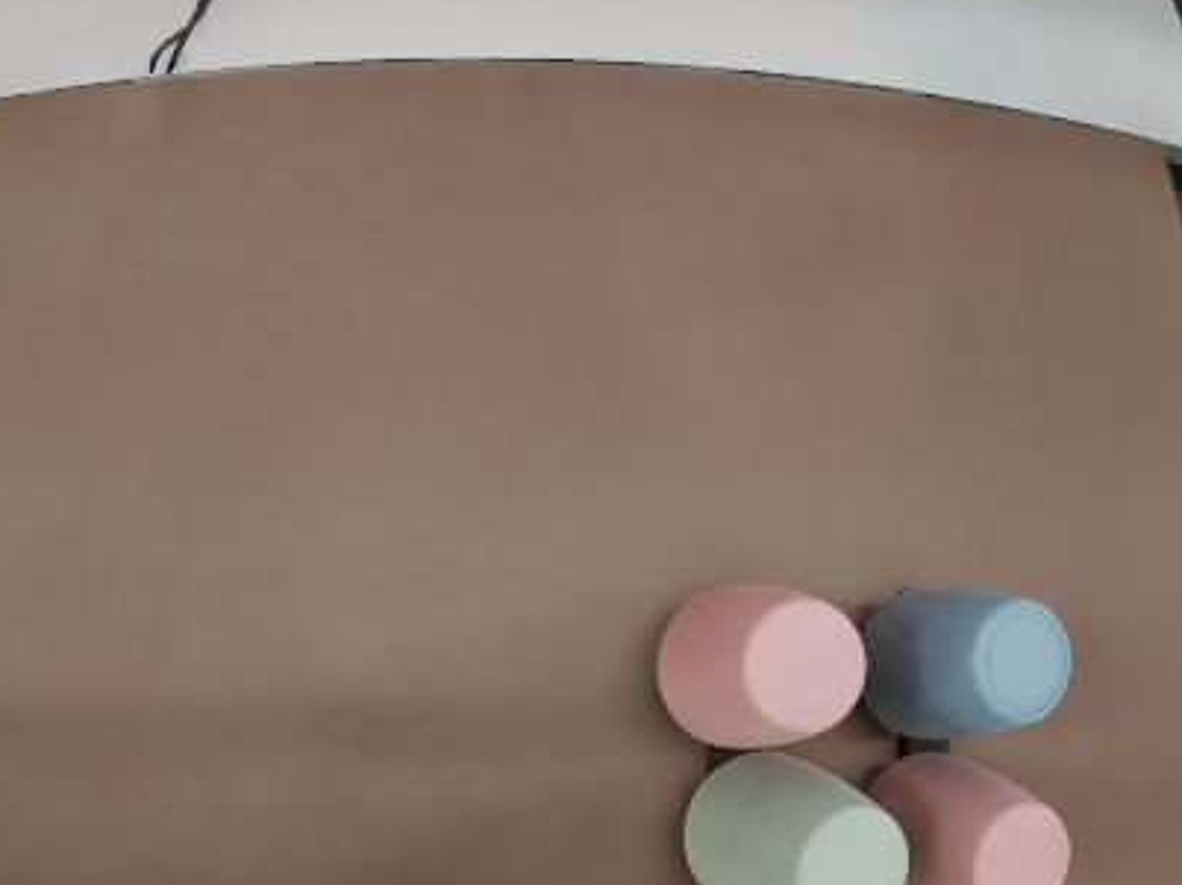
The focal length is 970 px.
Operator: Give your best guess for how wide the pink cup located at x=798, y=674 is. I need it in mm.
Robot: 69
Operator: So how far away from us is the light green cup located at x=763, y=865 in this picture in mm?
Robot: 379
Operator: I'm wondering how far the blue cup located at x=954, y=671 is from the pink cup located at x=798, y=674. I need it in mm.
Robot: 80
